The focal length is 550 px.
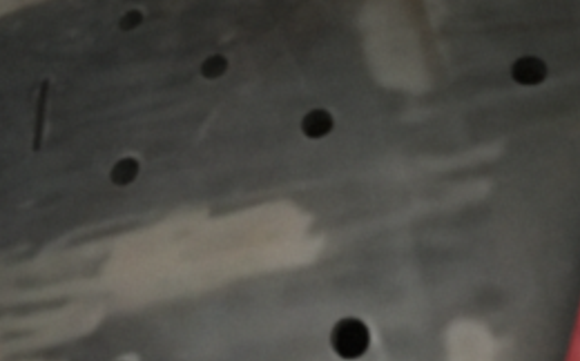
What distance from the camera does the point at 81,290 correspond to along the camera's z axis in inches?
10.25

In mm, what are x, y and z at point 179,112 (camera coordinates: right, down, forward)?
(-56, -35, 287)

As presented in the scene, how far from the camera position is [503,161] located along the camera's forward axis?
224 millimetres

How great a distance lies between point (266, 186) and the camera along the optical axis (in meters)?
0.254

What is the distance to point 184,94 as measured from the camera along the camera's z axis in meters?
0.291

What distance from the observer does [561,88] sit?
229 millimetres

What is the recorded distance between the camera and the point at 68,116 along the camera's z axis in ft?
1.011

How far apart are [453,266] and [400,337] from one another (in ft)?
0.115

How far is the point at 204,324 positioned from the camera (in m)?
0.235

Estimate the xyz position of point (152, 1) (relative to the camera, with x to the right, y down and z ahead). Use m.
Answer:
(-0.079, -0.106, 0.327)

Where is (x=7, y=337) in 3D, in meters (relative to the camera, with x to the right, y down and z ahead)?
(-0.126, 0.071, 0.262)

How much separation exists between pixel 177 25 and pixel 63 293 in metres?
0.153

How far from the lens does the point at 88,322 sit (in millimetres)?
253

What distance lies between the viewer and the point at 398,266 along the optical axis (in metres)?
0.220
